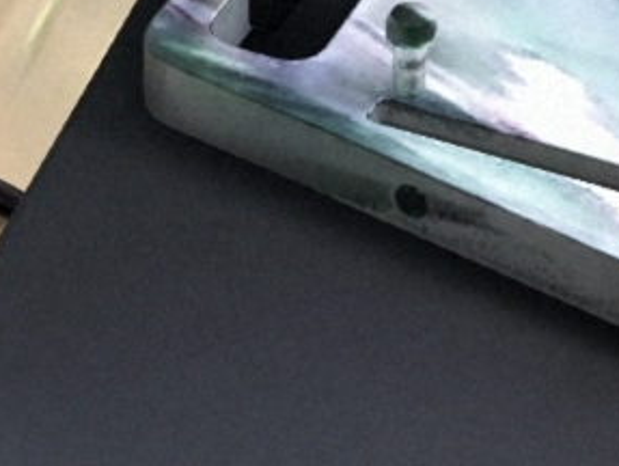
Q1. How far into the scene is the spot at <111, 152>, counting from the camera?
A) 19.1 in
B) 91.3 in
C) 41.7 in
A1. C

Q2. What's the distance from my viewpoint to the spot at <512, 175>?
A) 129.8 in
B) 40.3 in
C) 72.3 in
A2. B

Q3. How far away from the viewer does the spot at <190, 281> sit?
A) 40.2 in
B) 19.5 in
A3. A

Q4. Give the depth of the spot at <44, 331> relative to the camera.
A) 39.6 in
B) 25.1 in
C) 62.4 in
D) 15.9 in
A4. A

